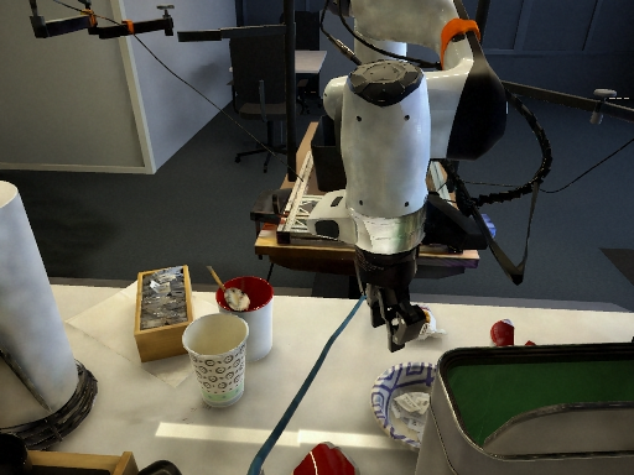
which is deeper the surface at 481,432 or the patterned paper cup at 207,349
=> the patterned paper cup at 207,349
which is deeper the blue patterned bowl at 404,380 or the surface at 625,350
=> the blue patterned bowl at 404,380
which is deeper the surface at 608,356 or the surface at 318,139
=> the surface at 318,139
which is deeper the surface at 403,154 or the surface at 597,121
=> the surface at 597,121
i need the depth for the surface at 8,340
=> 49.9 cm
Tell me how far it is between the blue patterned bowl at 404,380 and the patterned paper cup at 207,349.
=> 29.7 cm
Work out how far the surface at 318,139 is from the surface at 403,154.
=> 123.4 cm
